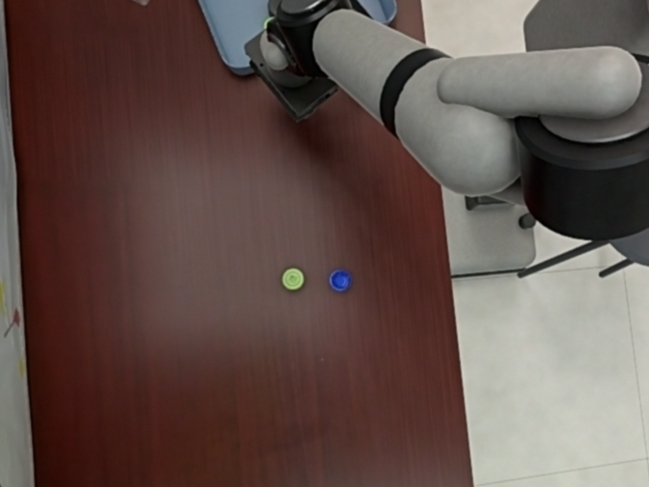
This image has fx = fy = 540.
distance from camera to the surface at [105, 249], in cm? 78.1 cm
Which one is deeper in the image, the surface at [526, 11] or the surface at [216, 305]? The surface at [526, 11]
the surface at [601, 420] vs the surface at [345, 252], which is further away The surface at [601, 420]
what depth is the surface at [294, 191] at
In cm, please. 81.1 cm
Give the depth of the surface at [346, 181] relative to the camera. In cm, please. 81.9 cm
